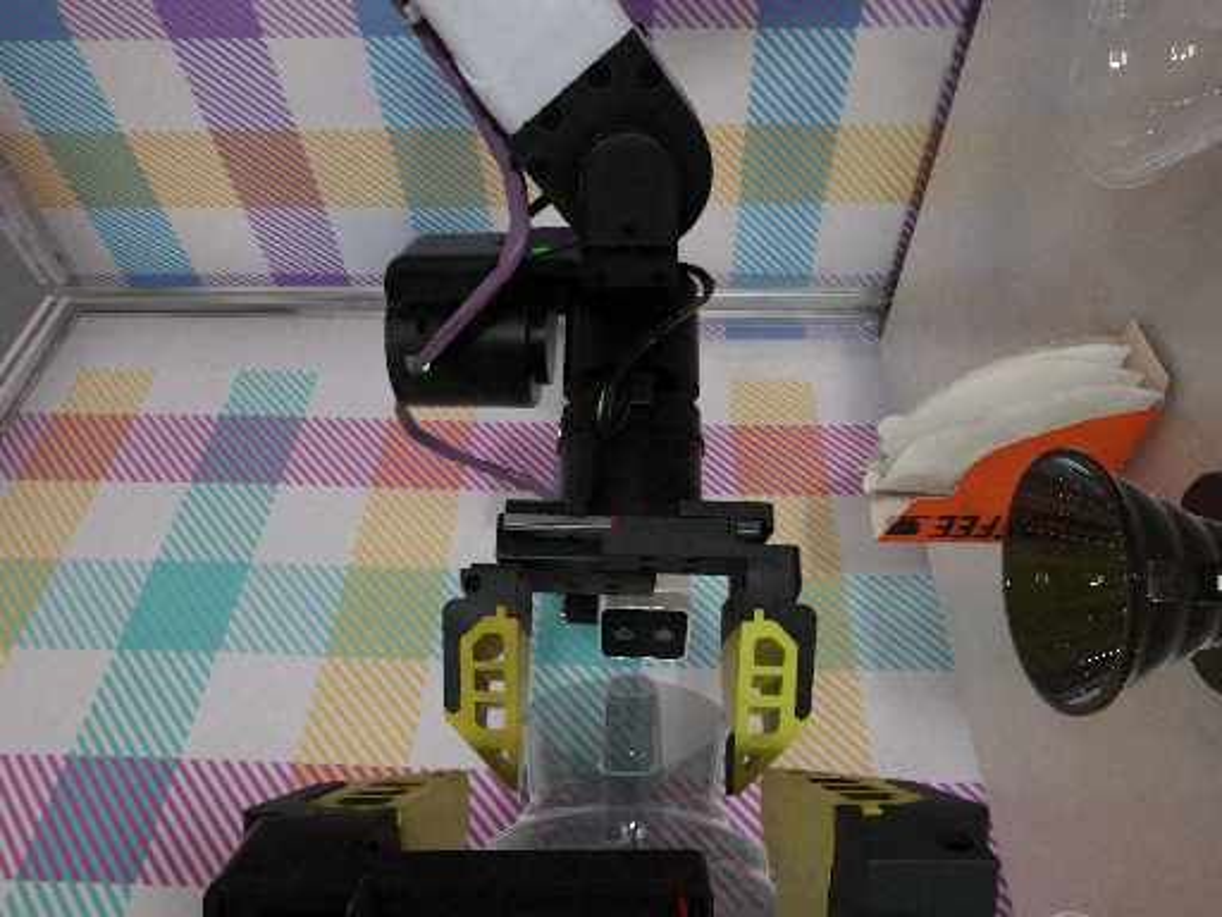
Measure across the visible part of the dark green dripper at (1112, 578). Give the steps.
Physical size ≈ 8.3 cm
Opposite edges: (1112, 472), (1112, 701)
Apparent size = 701 − 472 = 229 px
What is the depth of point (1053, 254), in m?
0.517
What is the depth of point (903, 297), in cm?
82.3
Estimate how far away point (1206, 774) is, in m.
0.370
